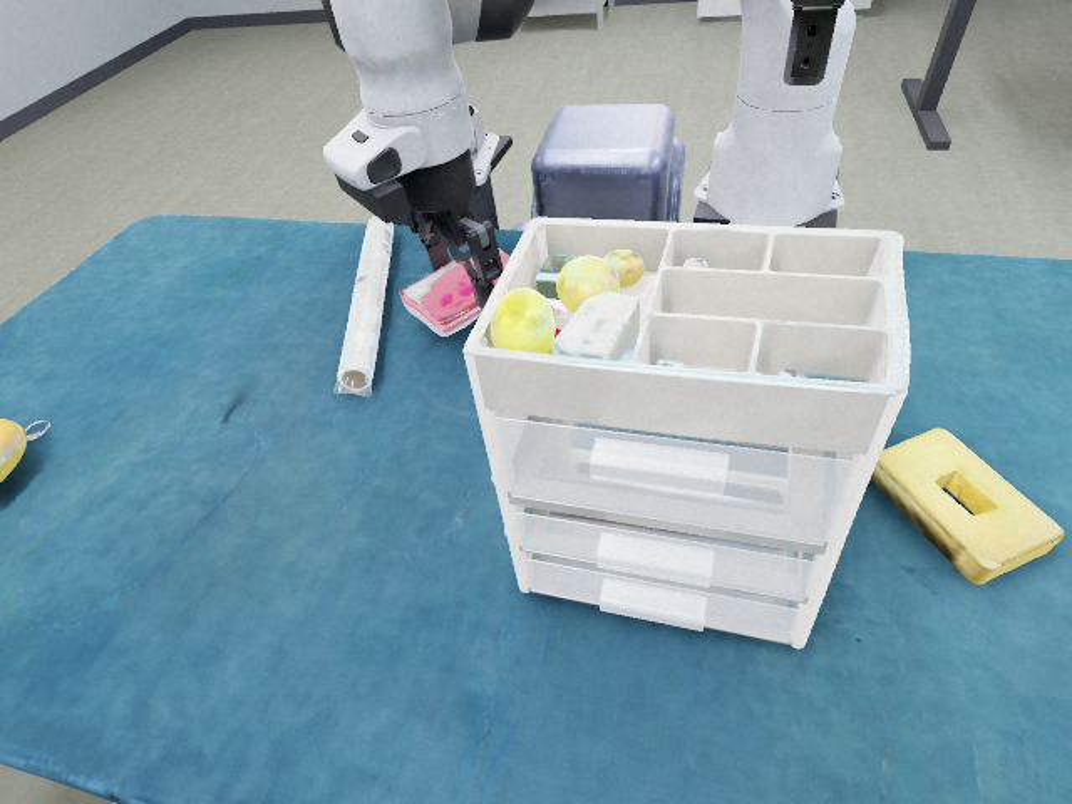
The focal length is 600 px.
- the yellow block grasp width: 7.7 centimetres
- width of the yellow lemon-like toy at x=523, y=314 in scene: 3.1 centimetres
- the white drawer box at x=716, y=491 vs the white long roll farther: the white long roll
